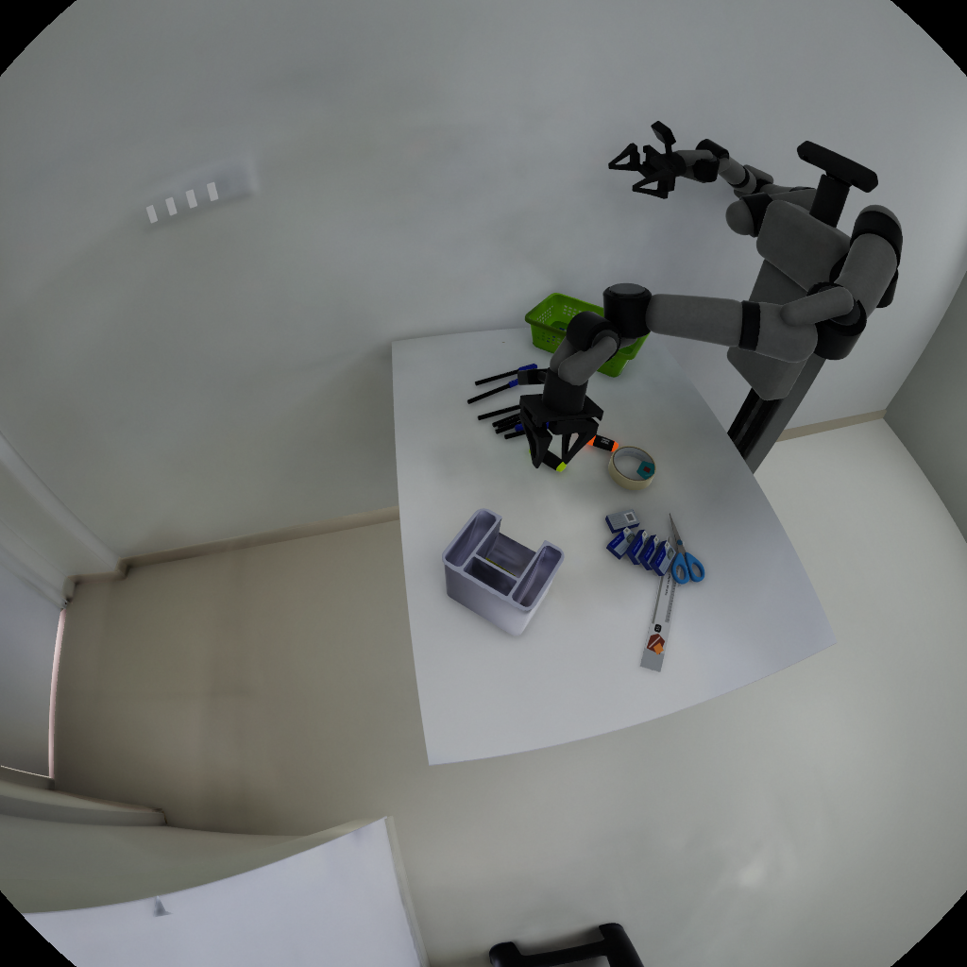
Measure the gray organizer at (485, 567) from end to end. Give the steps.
Actual size ≈ 14.1 cm
Edge pixels: (452, 541), (544, 596)
Size in the image = √((544 − 452)² + (596 − 541)²) = 107 px
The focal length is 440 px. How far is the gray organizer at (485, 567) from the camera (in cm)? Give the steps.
Distance from the camera = focal length × actual size / size in the image = 440 × 14.1 / 107 = 58.0 cm
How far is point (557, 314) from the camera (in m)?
1.058
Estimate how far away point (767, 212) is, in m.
0.602
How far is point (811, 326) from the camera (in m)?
0.394
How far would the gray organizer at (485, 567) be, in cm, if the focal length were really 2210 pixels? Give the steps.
Distance from the camera = focal length × actual size / size in the image = 2210 × 14.1 / 107 = 291.2 cm
